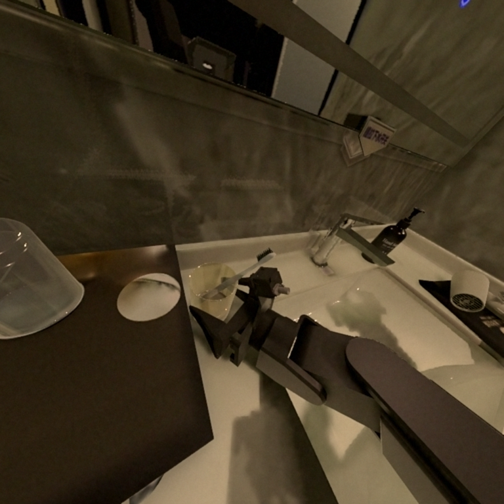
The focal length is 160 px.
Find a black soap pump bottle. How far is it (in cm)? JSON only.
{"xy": [398, 235], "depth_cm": 46.0}
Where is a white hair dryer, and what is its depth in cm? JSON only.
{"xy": [473, 299], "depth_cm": 43.2}
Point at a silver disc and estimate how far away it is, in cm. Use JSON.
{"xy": [138, 300], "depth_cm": 19.5}
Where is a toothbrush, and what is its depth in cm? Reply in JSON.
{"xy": [267, 252], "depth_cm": 21.8}
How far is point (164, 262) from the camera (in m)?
0.247
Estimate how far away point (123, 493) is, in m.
0.105
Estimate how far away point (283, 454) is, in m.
0.185
